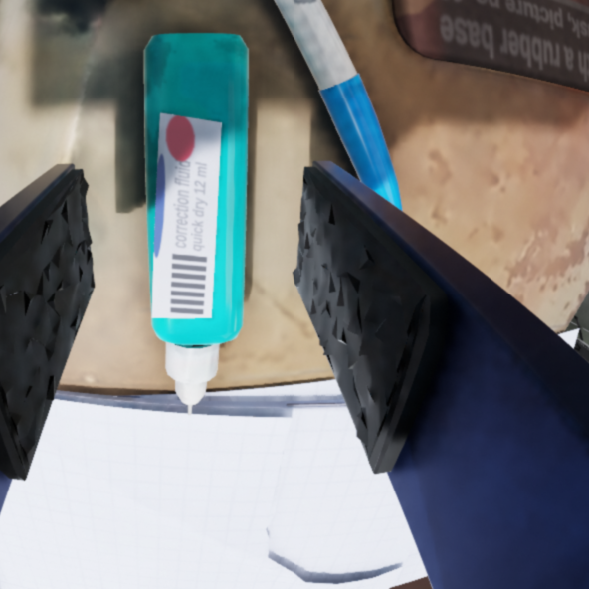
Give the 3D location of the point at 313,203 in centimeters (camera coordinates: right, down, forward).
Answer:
(0.4, -1.6, 7.7)

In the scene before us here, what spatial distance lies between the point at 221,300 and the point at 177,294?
0.010 m

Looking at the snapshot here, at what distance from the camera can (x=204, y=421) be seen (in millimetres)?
127

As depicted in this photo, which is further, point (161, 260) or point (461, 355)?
point (161, 260)

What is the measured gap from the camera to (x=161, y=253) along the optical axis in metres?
0.096

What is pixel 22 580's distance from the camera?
0.157m

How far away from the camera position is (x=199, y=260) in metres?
0.099

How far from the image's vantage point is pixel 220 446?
13.4cm

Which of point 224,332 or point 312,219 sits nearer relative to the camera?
point 312,219

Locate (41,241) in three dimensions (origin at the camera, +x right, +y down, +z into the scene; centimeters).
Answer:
(-3.2, -0.6, 5.1)

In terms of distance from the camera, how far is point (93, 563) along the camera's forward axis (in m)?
0.153

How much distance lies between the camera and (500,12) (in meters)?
0.103

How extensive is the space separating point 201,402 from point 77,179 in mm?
81

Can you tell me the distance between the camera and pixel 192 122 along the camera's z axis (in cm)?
8.6

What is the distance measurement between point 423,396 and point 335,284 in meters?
0.026

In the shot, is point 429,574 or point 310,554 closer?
point 429,574

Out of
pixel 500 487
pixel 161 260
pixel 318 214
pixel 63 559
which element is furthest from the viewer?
pixel 63 559

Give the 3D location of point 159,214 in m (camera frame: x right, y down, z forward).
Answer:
(-0.029, -0.017, 0.093)

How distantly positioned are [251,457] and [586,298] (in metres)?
0.814

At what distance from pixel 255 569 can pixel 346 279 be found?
0.512 feet

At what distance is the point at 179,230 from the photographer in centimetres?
9.5

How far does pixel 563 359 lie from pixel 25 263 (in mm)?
55

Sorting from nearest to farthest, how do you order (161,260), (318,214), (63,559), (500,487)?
(500,487) < (318,214) < (161,260) < (63,559)
